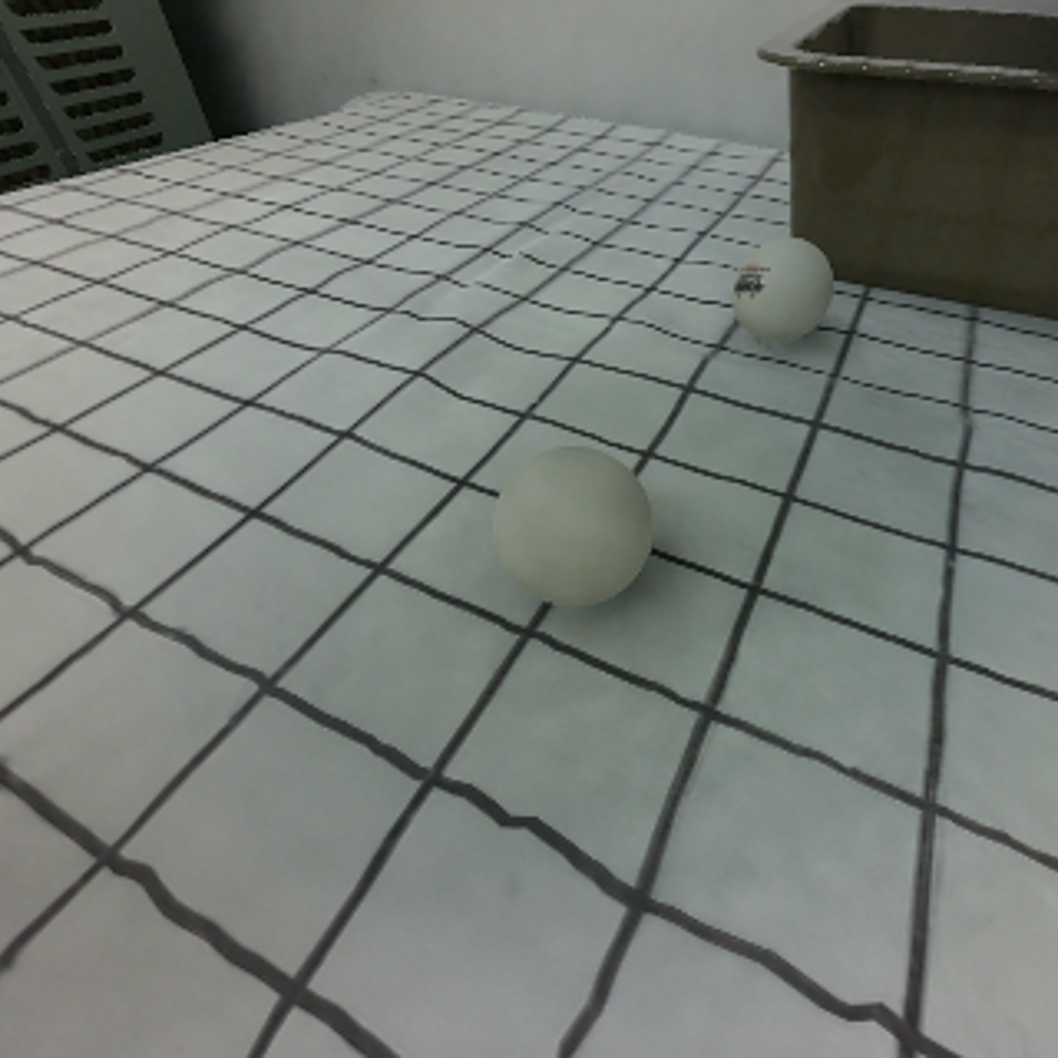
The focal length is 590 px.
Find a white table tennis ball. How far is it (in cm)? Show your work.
Location: (775, 312)
Opposite edges: (730, 290), (833, 290)
Apparent size = 833 − 730 = 103 px
Real size ≈ 3.9 cm
Distance = focal length × real size ÷ apparent size = 590 × 3.9 ÷ 103 = 22.3 cm
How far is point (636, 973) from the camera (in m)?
0.102
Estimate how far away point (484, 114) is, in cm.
52.4
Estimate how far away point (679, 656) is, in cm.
14.5
